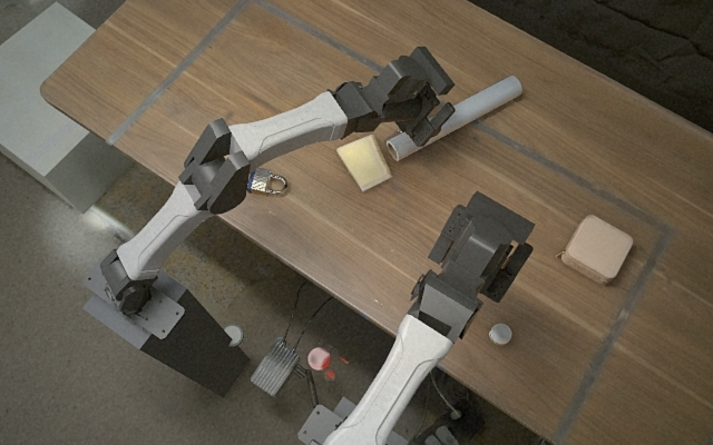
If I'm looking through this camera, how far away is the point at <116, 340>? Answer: The depth is 2.08 m.
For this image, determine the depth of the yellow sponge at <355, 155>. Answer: 1.34 m from the camera.
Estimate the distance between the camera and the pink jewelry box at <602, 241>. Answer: 1.24 m, roughly.
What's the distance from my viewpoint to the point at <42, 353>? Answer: It's roughly 2.07 m from the lens.
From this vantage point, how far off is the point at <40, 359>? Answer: 2.06 m from the camera.
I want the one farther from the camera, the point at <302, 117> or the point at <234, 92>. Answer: My answer is the point at <234, 92>.
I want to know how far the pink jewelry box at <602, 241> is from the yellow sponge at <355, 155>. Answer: They're about 0.51 m apart.
